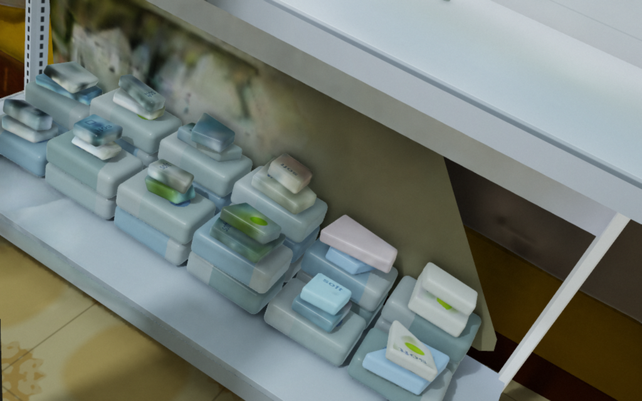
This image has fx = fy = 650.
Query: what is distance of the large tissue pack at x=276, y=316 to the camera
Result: approximately 1108 millimetres
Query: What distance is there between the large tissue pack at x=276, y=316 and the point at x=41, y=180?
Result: approximately 543 millimetres
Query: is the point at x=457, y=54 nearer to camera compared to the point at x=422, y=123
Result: yes
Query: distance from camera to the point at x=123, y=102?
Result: approximately 1243 millimetres
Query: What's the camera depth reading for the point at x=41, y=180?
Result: approximately 1256 millimetres
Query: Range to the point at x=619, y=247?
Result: approximately 1070 millimetres
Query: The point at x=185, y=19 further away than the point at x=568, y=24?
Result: yes
